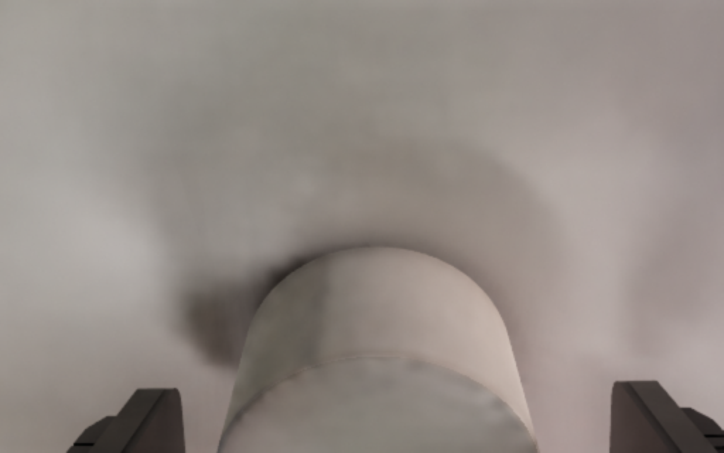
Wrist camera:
- Depth reading at point [720, 29]?
- about 5.3 in
- What is the distance between the camera and point [471, 150]?
- about 5.7 in
- distance point [144, 81] and point [81, 20]
- about 0.6 in
- Find the depth of point [275, 62].
- about 5.5 in
